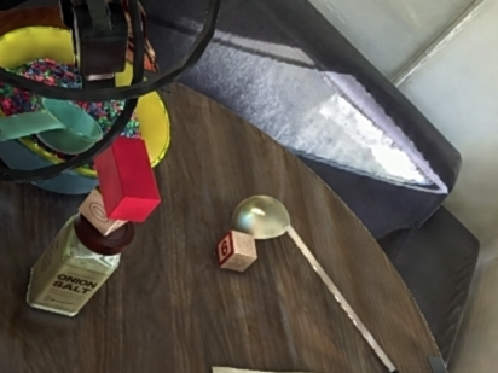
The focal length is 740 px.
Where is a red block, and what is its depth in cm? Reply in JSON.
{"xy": [137, 178], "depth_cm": 53.9}
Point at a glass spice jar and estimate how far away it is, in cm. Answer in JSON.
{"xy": [61, 270], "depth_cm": 57.8}
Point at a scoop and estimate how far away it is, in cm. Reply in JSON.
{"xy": [67, 121], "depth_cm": 70.7}
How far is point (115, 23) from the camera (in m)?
0.407
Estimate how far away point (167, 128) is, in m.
0.734
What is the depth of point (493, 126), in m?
2.173
